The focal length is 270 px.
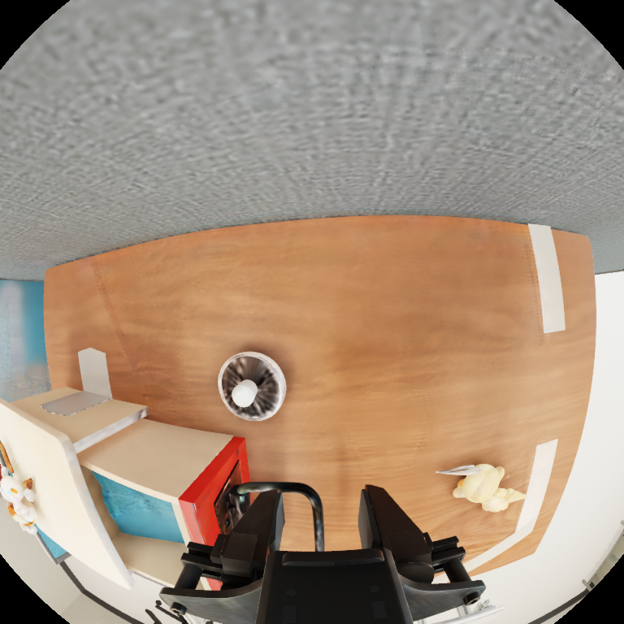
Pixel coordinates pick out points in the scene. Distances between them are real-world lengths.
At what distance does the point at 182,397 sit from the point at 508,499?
29.0 cm

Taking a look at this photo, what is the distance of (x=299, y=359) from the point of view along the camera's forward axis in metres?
0.186

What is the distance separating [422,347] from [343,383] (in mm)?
61

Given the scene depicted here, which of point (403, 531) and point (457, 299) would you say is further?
point (457, 299)

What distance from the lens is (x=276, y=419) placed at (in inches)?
7.41

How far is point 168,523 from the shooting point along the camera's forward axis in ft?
0.511

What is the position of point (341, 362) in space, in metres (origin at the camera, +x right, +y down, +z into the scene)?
(0.020, 0.035, 0.184)

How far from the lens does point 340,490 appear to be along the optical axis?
185 mm

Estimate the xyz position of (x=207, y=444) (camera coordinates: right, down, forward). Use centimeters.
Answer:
(-7.6, 9.6, 17.2)

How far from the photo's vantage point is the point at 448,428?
6.96 inches

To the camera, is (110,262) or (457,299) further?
(110,262)

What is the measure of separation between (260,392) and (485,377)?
16.6cm

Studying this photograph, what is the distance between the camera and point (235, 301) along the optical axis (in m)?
0.190

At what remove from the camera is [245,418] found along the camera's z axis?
0.564ft

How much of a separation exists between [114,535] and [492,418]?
0.347 meters

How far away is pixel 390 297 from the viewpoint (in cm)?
18.0
